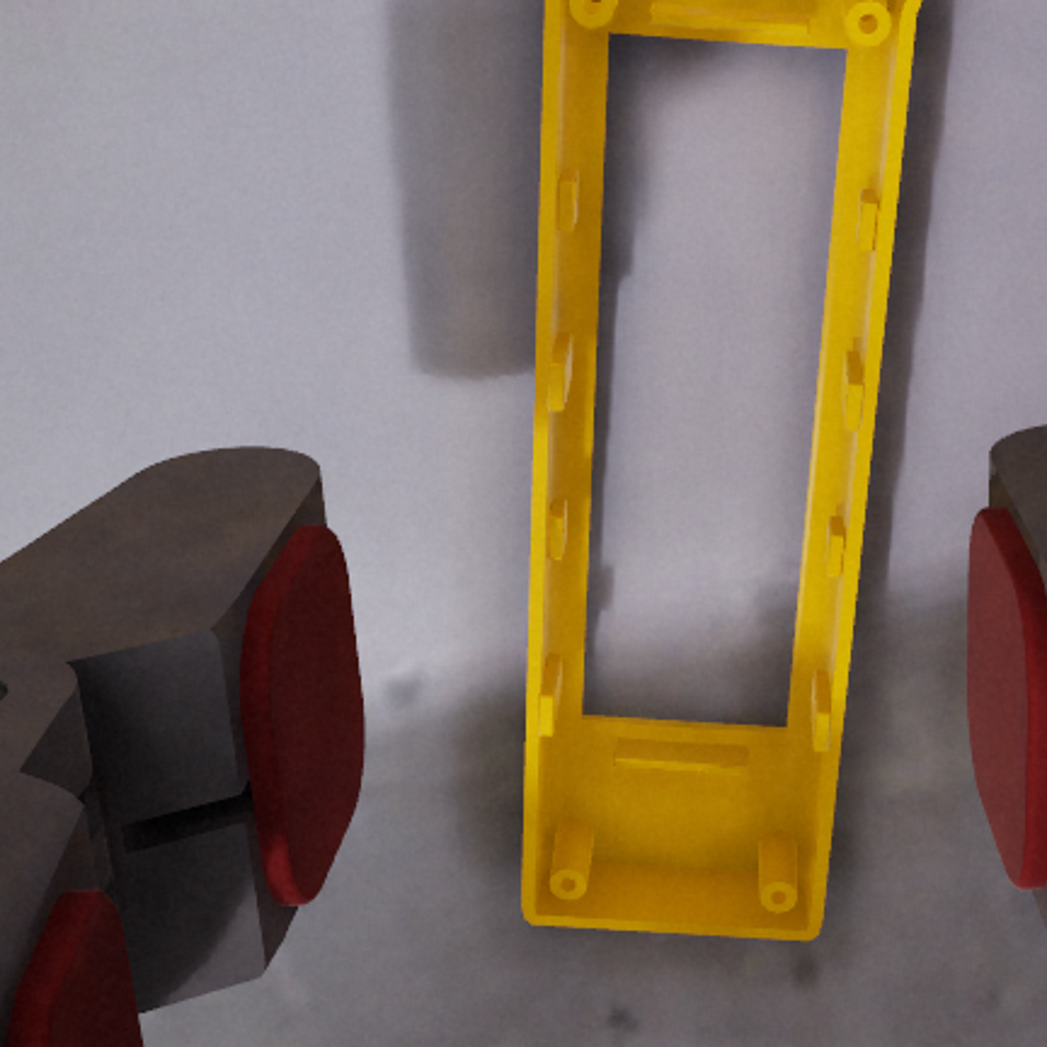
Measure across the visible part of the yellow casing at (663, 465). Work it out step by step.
Physical size: about 4.0 cm
Endpoints: (533, 462), (869, 470)
Size in the image = sqrt((869 - 533)^2 + (470 - 462)^2) = 336 px
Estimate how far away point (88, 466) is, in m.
0.260
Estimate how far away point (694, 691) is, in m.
0.272
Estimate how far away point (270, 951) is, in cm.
17.9
